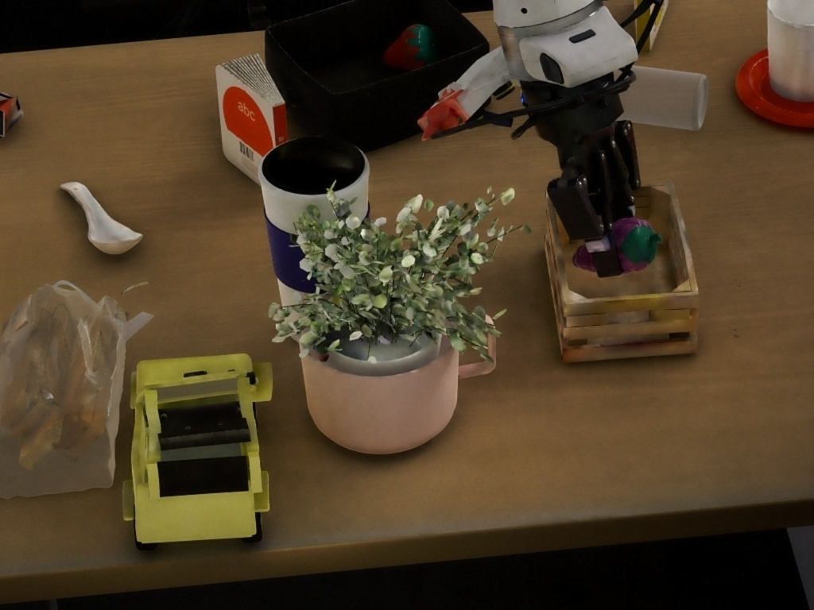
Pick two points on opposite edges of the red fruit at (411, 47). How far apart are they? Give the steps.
Real size ≈ 5.3 cm
Endpoints: (383, 58), (437, 39)
Size in the image = √((437 − 383)² + (58 − 39)²) = 57 px
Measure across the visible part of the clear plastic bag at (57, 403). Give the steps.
Real size ≈ 17.1 cm
Endpoints: (34, 496), (85, 293)
Size in the image = √((85 − 34)² + (496 − 293)²) = 209 px
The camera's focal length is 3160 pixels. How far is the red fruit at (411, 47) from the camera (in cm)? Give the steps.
Depth = focal length × real size ÷ size in the image = 3160 × 5.3 ÷ 57 = 293.8 cm
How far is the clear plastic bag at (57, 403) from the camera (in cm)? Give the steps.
Depth = focal length × real size ÷ size in the image = 3160 × 17.1 ÷ 209 = 258.5 cm
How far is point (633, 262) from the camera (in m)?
2.58
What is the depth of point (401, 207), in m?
2.75
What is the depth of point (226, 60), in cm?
295.1
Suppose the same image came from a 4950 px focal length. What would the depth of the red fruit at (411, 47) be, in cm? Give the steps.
Depth = focal length × real size ÷ size in the image = 4950 × 5.3 ÷ 57 = 460.3 cm
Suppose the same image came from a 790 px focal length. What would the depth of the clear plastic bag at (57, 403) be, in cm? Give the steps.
Depth = focal length × real size ÷ size in the image = 790 × 17.1 ÷ 209 = 64.6 cm
